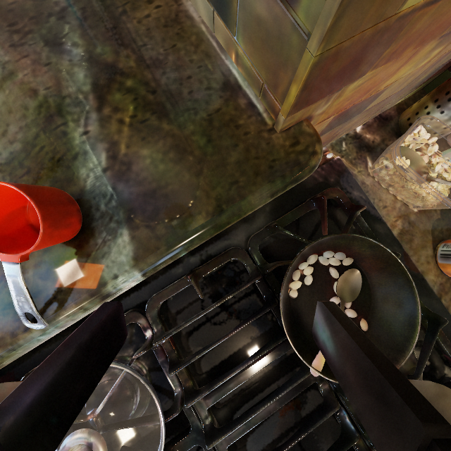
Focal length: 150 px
Q: Relative to my gripper, is the stove grate at pixel (302, 382) on the left or the right?
A: left
B: right
A: B
Q: The black frying pan at pixel (392, 306): how do the jaws need to move on all three axes to get there?
A: 26.1 centimetres to the left / 12.5 centimetres down / 12.8 centimetres forward
B: 26.1 centimetres to the right / 12.5 centimetres up / 12.8 centimetres forward
C: 26.1 centimetres to the right / 12.5 centimetres down / 12.8 centimetres forward
D: 26.1 centimetres to the left / 12.5 centimetres up / 12.8 centimetres forward
A: C
Q: Sideways distance, fingertips to the point at (229, 38)?
A: 0.6 centimetres to the right
Q: How long is a straight line from the fingertips to the spoon at pixel (352, 283)?
A: 105.6 centimetres
B: 27.5 centimetres
C: 206.9 centimetres
D: 53.9 centimetres
A: B
Q: does the gripper need to shift left to line up with the point at (421, 320)
A: No
B: Yes
A: A
